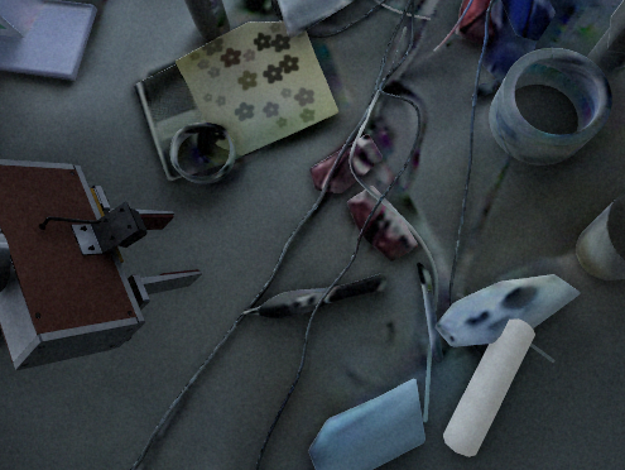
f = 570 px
<question>Looking at this photo, what's the depth of the pale spotted slab located at (503, 316)?
A) 103 cm
B) 52 cm</question>
<answer>B</answer>
<question>which of the surface at (369, 465) and the flower print card located at (275, 102) does the camera see from farther away
A) the flower print card located at (275, 102)
B) the surface at (369, 465)</question>
<answer>A</answer>
<question>From the camera's point of view, which is nearer: the surface at (354, 418) or the surface at (91, 248)?
A) the surface at (91, 248)
B) the surface at (354, 418)</question>
<answer>A</answer>
<question>The surface at (486, 372) and the surface at (179, 138): which one is nearer to the camera?
A) the surface at (179, 138)
B) the surface at (486, 372)</question>
<answer>B</answer>
